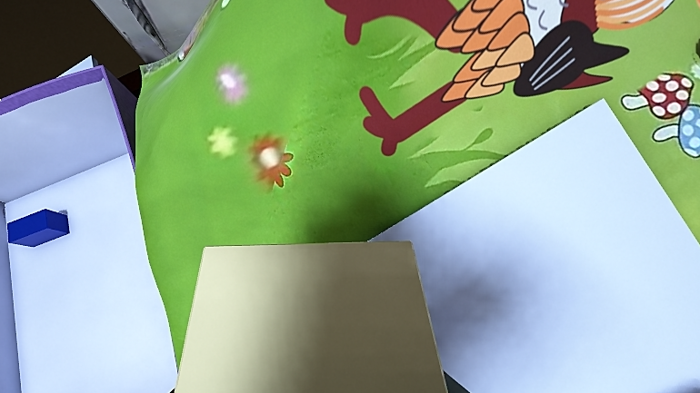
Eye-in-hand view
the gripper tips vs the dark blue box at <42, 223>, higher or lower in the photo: lower
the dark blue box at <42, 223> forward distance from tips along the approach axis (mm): 242
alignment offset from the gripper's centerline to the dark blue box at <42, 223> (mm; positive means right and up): -284, -55
